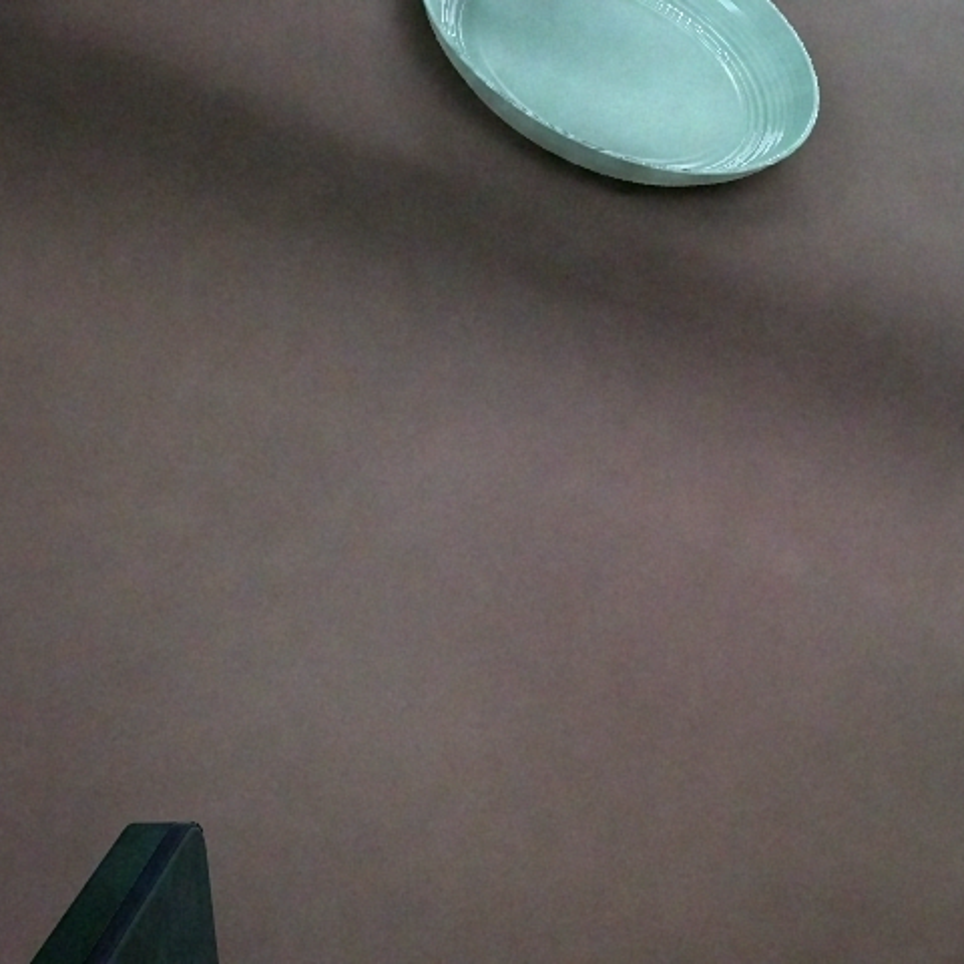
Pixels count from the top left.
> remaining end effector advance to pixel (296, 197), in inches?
16.3 in.
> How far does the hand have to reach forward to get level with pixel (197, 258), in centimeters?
37.1 cm.
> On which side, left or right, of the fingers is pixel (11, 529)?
Left.
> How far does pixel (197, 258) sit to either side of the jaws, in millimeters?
168 mm to the left.
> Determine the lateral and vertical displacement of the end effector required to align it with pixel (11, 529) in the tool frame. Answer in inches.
7.6 in to the left, 2.3 in down.
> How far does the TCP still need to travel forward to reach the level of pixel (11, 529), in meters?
0.257 m.
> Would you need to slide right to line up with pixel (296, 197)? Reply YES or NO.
NO.
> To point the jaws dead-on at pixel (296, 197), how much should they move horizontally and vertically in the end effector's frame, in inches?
5.6 in to the left, 0.9 in up.
